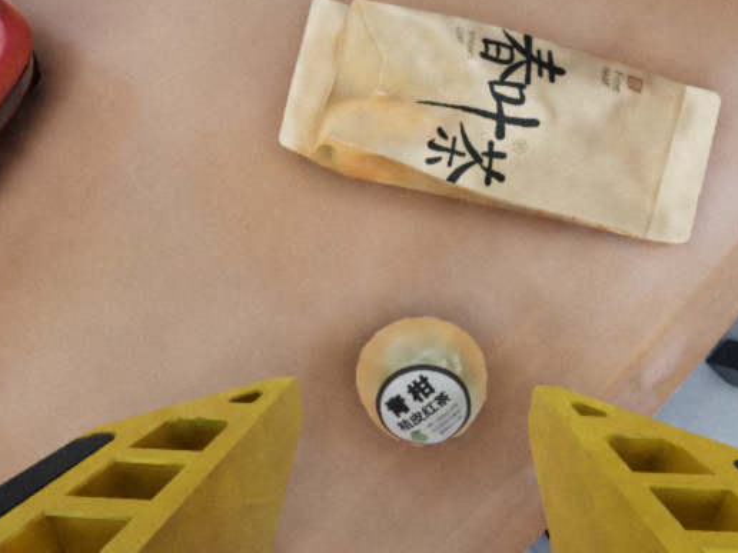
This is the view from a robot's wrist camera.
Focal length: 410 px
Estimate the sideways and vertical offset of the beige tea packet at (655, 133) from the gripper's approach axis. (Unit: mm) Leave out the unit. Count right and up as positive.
(75, 47)
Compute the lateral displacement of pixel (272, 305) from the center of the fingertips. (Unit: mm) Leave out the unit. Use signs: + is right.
-48
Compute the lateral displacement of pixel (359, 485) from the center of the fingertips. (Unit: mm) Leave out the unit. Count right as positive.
-17
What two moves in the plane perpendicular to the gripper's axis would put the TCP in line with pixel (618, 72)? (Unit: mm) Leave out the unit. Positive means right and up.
(61, 65)
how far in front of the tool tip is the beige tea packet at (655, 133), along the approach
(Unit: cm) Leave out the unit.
6.8
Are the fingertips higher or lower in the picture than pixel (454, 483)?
higher
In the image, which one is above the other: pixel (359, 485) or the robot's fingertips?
the robot's fingertips
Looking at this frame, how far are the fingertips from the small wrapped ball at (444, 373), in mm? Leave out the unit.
13
